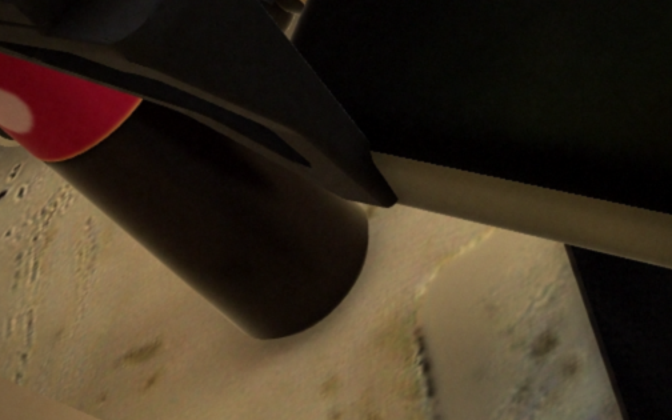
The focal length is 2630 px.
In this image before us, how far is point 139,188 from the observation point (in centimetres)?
70.0

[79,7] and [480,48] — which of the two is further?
[480,48]

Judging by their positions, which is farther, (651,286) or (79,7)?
(651,286)

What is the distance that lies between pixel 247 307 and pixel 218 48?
35.0 cm

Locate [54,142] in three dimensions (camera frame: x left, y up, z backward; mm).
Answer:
(74, 18, -689)

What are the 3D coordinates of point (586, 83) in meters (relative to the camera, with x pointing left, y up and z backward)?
(-0.038, 0.019, -0.395)

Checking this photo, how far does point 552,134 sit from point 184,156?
1.031 ft

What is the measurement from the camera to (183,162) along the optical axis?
2.292 feet

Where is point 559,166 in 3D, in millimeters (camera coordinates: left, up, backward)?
(-33, 6, -387)

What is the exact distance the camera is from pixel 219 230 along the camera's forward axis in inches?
28.03

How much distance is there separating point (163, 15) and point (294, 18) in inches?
18.23

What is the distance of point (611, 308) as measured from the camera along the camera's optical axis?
0.65 meters

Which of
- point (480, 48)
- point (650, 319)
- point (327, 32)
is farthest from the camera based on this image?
point (650, 319)

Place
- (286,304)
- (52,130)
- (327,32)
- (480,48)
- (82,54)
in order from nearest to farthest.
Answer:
(82,54) → (480,48) → (327,32) → (52,130) → (286,304)

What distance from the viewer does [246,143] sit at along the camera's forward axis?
0.44 m

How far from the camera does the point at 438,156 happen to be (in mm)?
411

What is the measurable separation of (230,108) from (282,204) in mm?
315

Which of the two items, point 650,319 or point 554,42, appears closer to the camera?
point 554,42

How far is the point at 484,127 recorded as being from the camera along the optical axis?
0.41 metres

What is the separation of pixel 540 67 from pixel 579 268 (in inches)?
10.53

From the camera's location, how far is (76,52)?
1.273 ft

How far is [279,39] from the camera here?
39.7 centimetres
